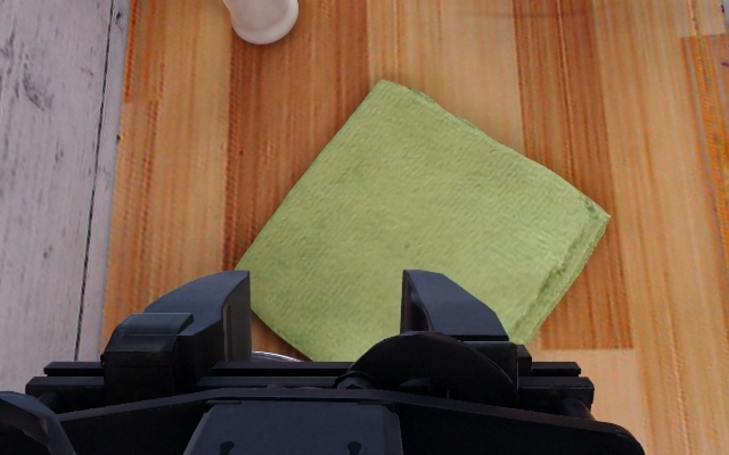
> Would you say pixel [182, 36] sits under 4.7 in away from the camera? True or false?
False
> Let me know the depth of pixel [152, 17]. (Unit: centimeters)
Roughly 27.4 cm
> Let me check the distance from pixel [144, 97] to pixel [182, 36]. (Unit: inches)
Roughly 1.3 in
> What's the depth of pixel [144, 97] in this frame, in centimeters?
Roughly 26.5 cm
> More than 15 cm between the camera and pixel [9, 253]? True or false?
True
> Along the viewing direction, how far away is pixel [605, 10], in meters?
Roughly 0.242 m
